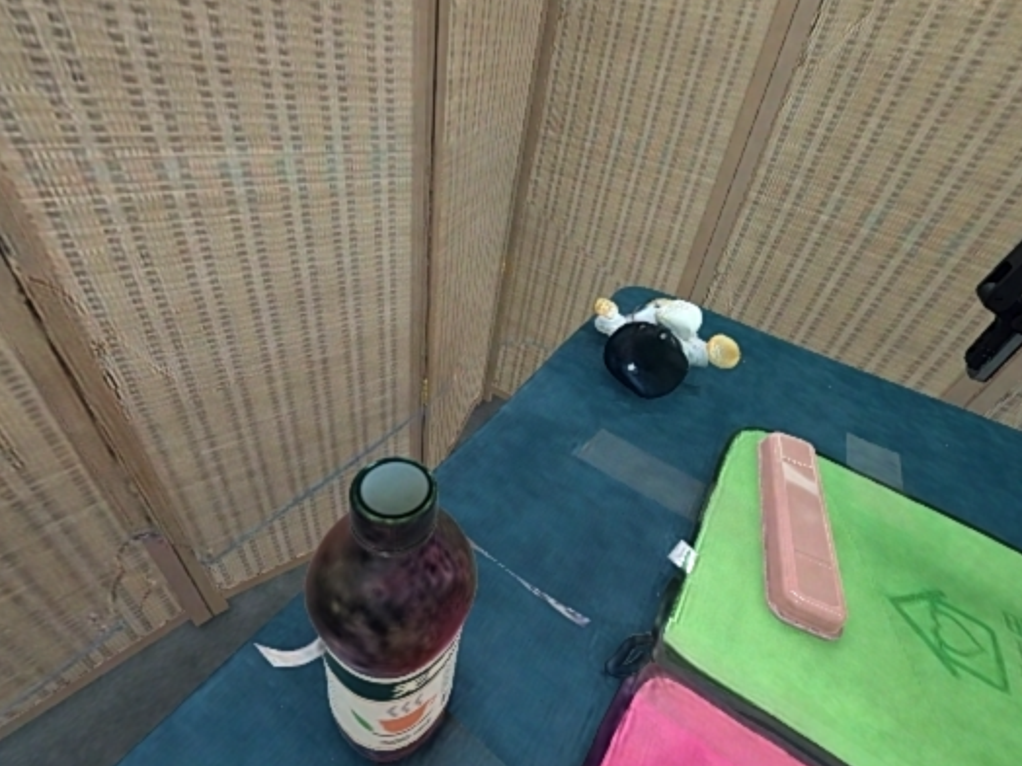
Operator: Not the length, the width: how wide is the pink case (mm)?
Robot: Roughly 53 millimeters.
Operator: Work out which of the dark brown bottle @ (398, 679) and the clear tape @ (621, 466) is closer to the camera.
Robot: The dark brown bottle.
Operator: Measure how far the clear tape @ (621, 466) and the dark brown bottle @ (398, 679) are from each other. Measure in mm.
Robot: Roughly 303 millimeters.
